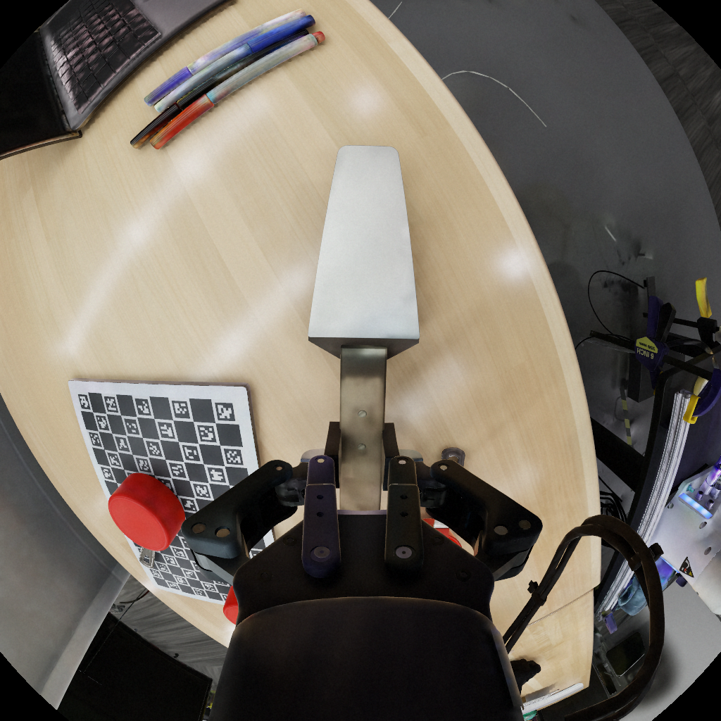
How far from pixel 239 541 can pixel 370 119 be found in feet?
0.81

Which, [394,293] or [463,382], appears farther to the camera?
[463,382]

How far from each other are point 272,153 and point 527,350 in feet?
0.76

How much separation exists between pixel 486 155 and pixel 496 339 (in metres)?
0.13

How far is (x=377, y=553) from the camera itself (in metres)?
0.09

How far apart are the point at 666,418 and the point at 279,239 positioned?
1.775 ft

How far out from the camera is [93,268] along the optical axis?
0.644 ft

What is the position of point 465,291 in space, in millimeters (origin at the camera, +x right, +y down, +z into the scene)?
(72, -47, 207)

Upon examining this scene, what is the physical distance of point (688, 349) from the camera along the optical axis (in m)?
0.86

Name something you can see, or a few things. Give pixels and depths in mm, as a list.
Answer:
- metal spatula (357, 272): 158 mm
- marker (286, 49): 147 mm
- red measuring cup (129, 505): 205 mm

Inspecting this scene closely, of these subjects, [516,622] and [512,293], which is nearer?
[516,622]

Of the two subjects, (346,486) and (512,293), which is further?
(512,293)

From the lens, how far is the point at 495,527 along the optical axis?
0.314 ft

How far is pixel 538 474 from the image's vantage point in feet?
0.82

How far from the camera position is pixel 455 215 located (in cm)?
19.3

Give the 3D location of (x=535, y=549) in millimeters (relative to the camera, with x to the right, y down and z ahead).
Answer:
(198, 214, 279)

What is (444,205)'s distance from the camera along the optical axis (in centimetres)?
19.1

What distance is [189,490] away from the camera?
0.795 ft
